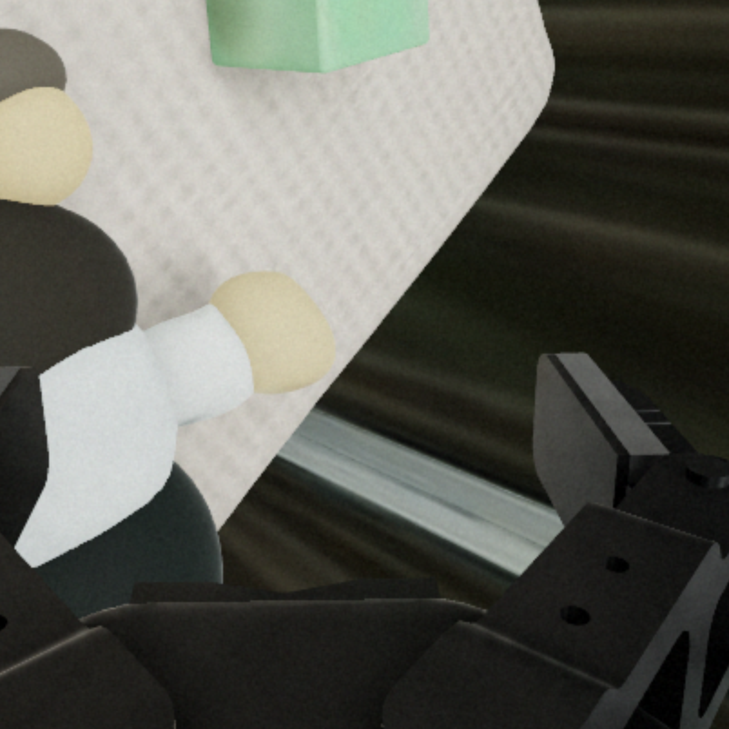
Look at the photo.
Next: the spot at pixel 515,679 or the green cube at 312,6, which is closer to the camera?
Answer:
the spot at pixel 515,679
Find which of the spot at pixel 568,437 and the spot at pixel 291,300 lies farther from the camera.
Answer:
the spot at pixel 291,300
Depth reading at the spot at pixel 577,686? Give it in cm.
Answer:
approx. 6.9 cm
